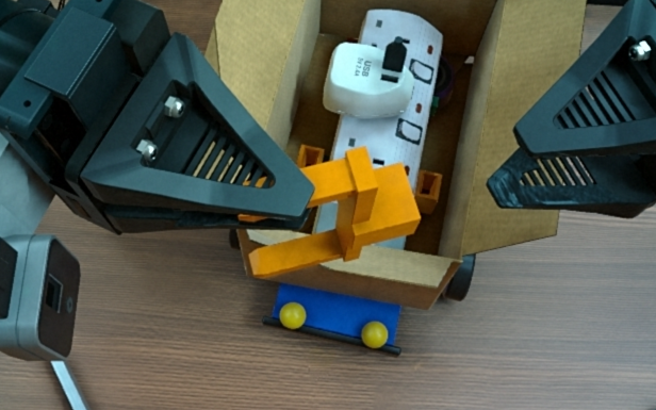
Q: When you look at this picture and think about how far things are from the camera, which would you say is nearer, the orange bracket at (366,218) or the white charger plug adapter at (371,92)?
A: orange bracket
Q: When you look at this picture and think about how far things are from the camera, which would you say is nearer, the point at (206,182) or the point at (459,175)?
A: point at (206,182)
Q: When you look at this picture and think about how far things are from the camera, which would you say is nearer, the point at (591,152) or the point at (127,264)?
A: point at (591,152)
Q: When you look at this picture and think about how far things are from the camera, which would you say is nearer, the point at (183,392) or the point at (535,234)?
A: point at (535,234)
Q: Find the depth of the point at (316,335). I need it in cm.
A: 56.5
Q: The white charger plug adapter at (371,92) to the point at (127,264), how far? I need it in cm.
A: 24.8
